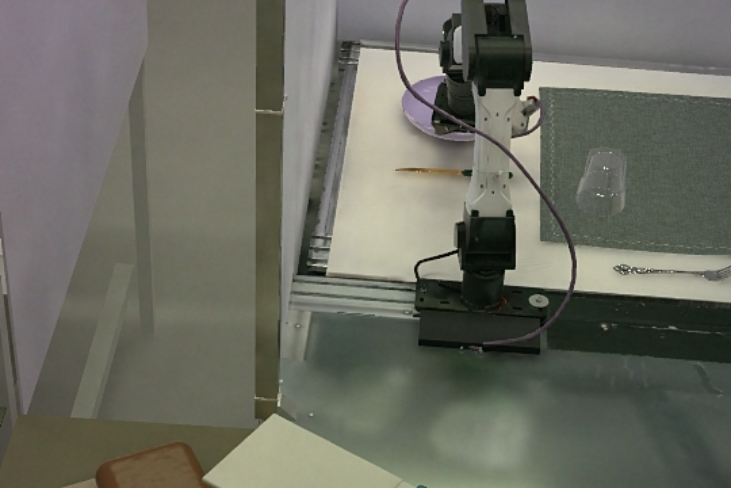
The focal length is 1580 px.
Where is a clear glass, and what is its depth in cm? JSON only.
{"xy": [604, 187], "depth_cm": 258.5}
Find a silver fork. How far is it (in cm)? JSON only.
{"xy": [712, 277], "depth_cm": 249.8}
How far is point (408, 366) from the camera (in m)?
2.276
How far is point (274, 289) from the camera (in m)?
2.029
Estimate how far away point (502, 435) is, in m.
2.174
